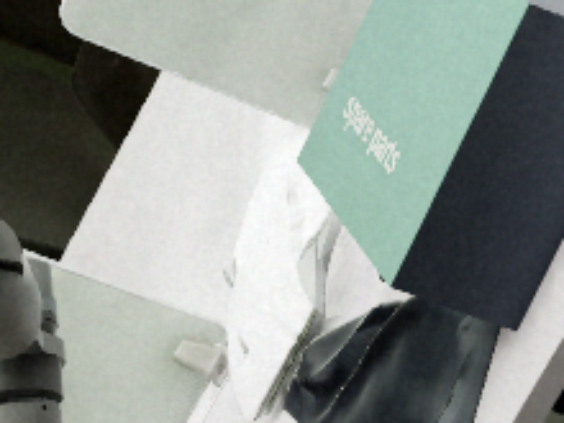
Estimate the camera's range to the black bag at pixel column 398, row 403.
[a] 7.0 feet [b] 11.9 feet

[b] 11.9 feet

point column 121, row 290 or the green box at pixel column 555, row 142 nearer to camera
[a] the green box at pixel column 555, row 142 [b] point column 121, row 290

[a] the green box at pixel column 555, row 142

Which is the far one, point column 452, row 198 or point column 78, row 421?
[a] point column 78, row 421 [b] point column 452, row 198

[a] point column 78, row 421

